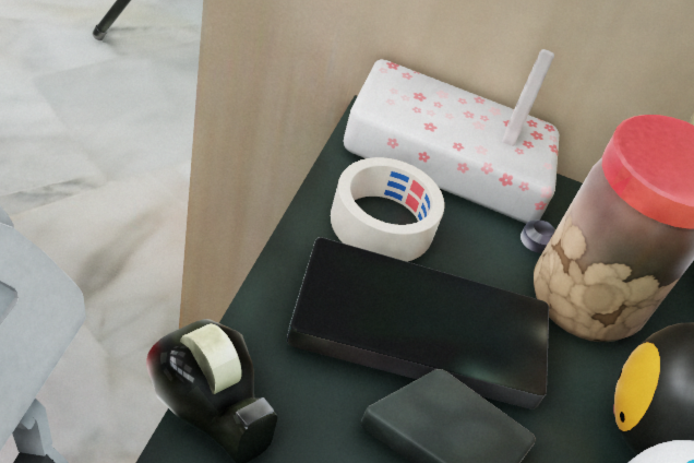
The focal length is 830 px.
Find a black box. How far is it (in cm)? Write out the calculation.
Pixel: (367, 319)
Opposite edges: (300, 289), (547, 360)
Size in the image = √((547 - 300)² + (360 - 289)²) = 257 px
Real size ≈ 20.0 cm
Distance from the camera = focal length × real size / size in the image = 830 × 20.0 / 257 = 64.6 cm
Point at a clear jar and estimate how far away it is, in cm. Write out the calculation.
Pixel: (641, 254)
Opposite edges: (579, 190), (687, 268)
Size in the image = √((687 - 579)² + (268 - 190)²) = 133 px
Real size ≈ 10.0 cm
Distance from the camera = focal length × real size / size in the image = 830 × 10.0 / 133 = 62.4 cm
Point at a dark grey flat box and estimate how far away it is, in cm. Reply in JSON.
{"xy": [438, 440], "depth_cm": 58.0}
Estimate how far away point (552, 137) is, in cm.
78.0
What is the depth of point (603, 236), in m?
0.620
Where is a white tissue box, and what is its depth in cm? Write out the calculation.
Pixel: (502, 149)
Opposite edges: (344, 147), (558, 135)
Size in the image = √((558 - 344)² + (147 - 135)²) = 214 px
Real size ≈ 20.1 cm
Distance from the camera = focal length × real size / size in the image = 830 × 20.1 / 214 = 78.0 cm
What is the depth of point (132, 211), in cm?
147.1
